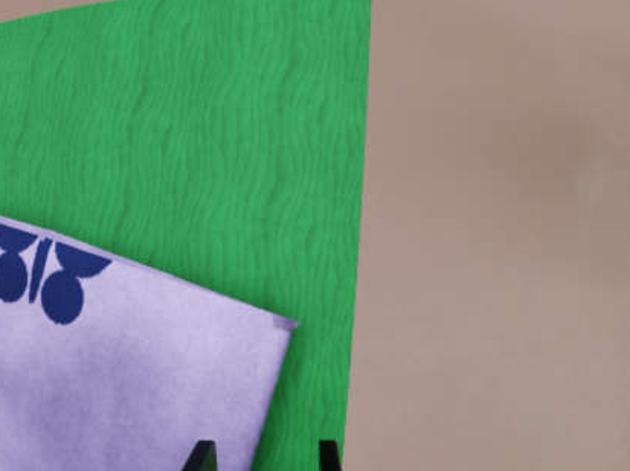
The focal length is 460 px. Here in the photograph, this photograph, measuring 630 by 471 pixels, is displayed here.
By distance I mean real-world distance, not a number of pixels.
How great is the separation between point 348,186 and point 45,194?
0.170 meters

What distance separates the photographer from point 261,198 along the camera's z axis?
226 mm

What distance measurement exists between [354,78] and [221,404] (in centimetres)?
17.5

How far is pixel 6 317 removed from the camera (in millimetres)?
214

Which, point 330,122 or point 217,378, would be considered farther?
point 330,122

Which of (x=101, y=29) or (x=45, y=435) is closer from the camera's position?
(x=45, y=435)

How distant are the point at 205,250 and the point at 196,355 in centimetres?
5.2

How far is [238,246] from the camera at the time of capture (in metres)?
0.225

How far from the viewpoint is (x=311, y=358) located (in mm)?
219

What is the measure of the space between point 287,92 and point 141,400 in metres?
0.171

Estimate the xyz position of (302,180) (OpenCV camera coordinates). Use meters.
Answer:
(-0.006, -0.027, 0.226)

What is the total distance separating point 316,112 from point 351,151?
27 mm

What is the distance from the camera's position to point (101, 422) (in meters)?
0.205

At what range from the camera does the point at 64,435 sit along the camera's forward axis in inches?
8.15

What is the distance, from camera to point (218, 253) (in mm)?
225

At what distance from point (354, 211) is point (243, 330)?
0.255ft

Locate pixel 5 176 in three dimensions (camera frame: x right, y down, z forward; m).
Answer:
(-0.186, -0.040, 0.235)

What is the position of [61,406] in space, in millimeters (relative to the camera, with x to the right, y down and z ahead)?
(-135, 88, 208)

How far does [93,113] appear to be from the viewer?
0.770 ft

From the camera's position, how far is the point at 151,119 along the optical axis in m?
0.232
